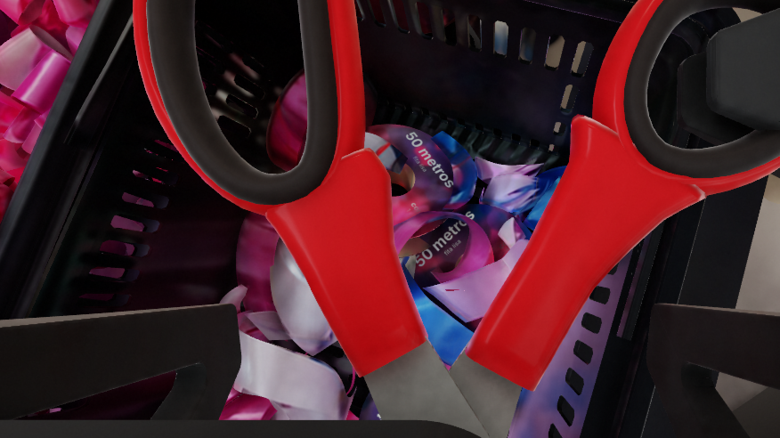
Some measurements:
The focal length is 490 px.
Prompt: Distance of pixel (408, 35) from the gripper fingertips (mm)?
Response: about 237 mm

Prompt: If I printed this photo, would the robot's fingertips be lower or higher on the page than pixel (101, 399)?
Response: higher

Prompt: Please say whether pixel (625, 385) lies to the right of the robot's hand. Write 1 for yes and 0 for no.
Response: 1

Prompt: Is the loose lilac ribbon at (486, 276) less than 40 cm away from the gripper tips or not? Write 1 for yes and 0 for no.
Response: 1

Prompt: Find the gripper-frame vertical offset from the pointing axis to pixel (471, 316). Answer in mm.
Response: down by 106 mm

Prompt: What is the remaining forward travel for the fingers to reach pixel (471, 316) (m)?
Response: about 0.231 m

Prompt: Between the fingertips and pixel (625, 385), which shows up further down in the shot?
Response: pixel (625, 385)

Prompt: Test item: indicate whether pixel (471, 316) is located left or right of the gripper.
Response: right

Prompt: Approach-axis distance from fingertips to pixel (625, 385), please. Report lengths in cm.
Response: about 7.9 cm

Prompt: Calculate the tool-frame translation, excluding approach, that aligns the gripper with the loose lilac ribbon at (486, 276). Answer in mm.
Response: right by 30 mm; down by 77 mm

